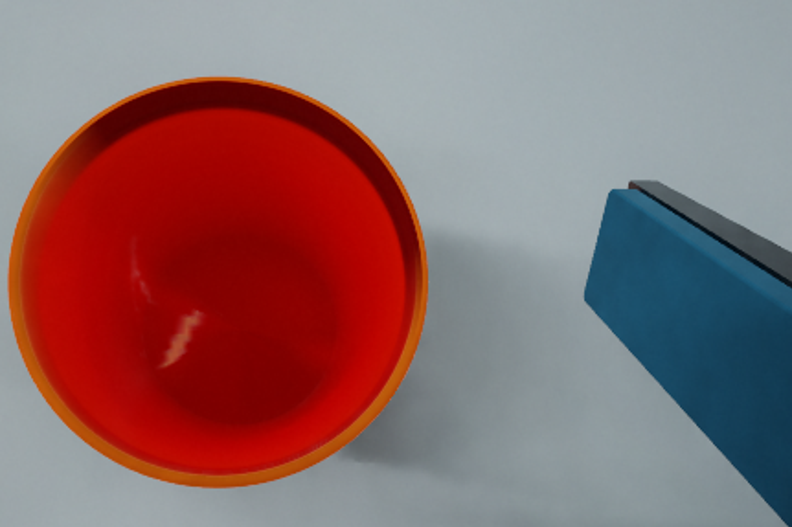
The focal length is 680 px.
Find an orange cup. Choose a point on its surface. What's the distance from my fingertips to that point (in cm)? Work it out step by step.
Where the fingertips would meet: pixel (263, 242), depth ≈ 8.7 cm
Orange cup: pixel (226, 204), depth ≈ 16.4 cm
Ahead = object depth − fingertip depth = 16.4 − 8.7 = 7.7 cm
Right of the fingertips ≈ -1.3 cm
Down from the fingertips ≈ -1.9 cm
Total distance = √(ahead² + right² + down²) = √(7.7² + (-1.3)² + (-1.9)²) = 8.0 cm
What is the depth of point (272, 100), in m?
0.12
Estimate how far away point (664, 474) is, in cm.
18.9
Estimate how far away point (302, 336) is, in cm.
18.6
